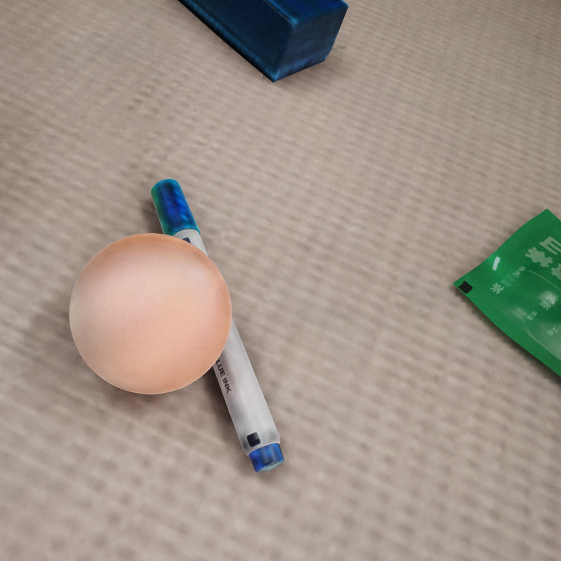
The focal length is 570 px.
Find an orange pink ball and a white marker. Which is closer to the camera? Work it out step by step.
Orange pink ball: pixel (131, 334), depth ≈ 18.9 cm
White marker: pixel (266, 451), depth ≈ 21.3 cm
Compare the depths: 18.9 < 21.3
Closer to the camera: orange pink ball
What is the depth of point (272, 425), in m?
0.219
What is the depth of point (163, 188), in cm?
27.6
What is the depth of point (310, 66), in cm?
37.5
